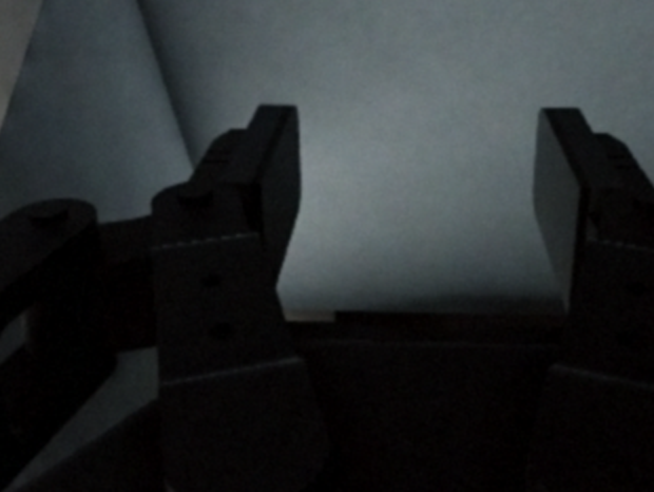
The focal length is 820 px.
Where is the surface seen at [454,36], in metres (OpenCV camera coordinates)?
(0.062, -0.102, 0.381)

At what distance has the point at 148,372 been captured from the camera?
0.399 m

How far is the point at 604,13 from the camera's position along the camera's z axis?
1.196 feet

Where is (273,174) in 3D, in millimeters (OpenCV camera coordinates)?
(-8, -12, 131)

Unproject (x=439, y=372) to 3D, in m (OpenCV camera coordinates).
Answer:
(0.011, 0.012, 0.083)

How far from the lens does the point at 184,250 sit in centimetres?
9.3

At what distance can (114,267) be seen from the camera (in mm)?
111

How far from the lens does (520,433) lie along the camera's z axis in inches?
2.96

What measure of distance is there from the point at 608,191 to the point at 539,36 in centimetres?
28.6

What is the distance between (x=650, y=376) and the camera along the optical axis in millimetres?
71

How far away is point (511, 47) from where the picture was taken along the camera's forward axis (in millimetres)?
387

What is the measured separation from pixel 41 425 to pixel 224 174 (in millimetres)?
41

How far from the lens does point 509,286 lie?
2.005ft

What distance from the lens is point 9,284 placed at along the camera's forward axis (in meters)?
0.098
